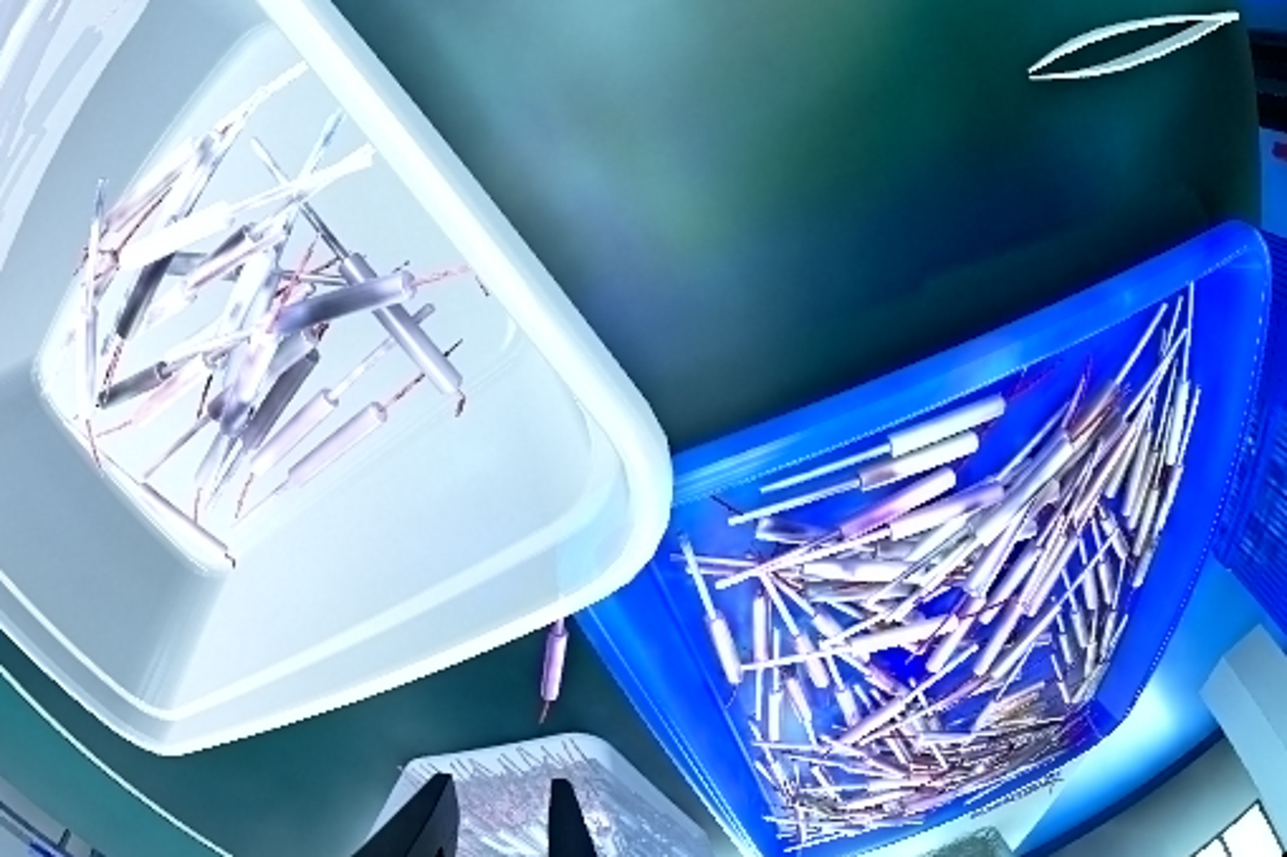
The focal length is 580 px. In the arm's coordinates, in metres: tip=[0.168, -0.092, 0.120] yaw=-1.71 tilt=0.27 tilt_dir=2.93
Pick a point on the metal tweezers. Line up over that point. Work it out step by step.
Metal tweezers: pixel (1055, 54)
Spot straight below the gripper: (533, 553)
Offset right in the image ≈ 0.125 m
Offset up in the image ≈ 0.144 m
Image right, in the arm's axes = (cos(yaw), sin(yaw)) = (cos(-1.71), sin(-1.71)) = (-0.139, -0.990)
Image up, in the arm's axes = (-sin(yaw), cos(yaw)) = (0.990, -0.139)
Move = offset right × image right + offset up × image up = 0.125 × (-0.139, -0.990) + 0.144 × (0.990, -0.139) = (0.125, -0.144) m
Goal = tip + move = (0.168, -0.092) + (0.125, -0.144) = (0.293, -0.236) m
Length of the move = √(0.125² + (-0.144)²) = 0.191 m
Already lined up (within 0.02 m)? 0.191 ≥ 0.02, so no
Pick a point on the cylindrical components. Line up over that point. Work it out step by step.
Cylindrical components: pixel (243, 377)
Spot straight below the gripper: (533, 553)
Offset right in the image ≈ -0.059 m
Offset up in the image ≈ 0.065 m
Image right, in the arm's axes = (cos(yaw), sin(yaw)) = (cos(-1.71), sin(-1.71)) = (-0.139, -0.990)
Image up, in the arm's axes = (-sin(yaw), cos(yaw)) = (0.990, -0.139)
Move = offset right × image right + offset up × image up = -0.059 × (-0.139, -0.990) + 0.065 × (0.990, -0.139) = (0.073, 0.049) m
Goal = tip + move = (0.168, -0.092) + (0.073, 0.049) = (0.241, -0.043) m
Length of the move = √(0.073² + 0.049²) = 0.088 m
Already lined up (within 0.02 m)? 0.088 ≥ 0.02, so no
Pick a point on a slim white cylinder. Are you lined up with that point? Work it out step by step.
Slim white cylinder: pixel (964, 418)
Spot straight below the gripper: (533, 553)
Offset right in the image ≈ 0.112 m
Offset up in the image ≈ 0.049 m
Image right, in the arm's axes = (cos(yaw), sin(yaw)) = (cos(-1.71), sin(-1.71)) = (-0.139, -0.990)
Image up, in the arm's axes = (-sin(yaw), cos(yaw)) = (0.990, -0.139)
Move = offset right × image right + offset up × image up = 0.112 × (-0.139, -0.990) + 0.049 × (0.990, -0.139) = (0.033, -0.118) m
Goal = tip + move = (0.168, -0.092) + (0.033, -0.118) = (0.201, -0.210) m
Length of the move = √(0.033² + (-0.118)²) = 0.123 m
Lined up (within 0.02 m)? 0.123 ≥ 0.02, so no
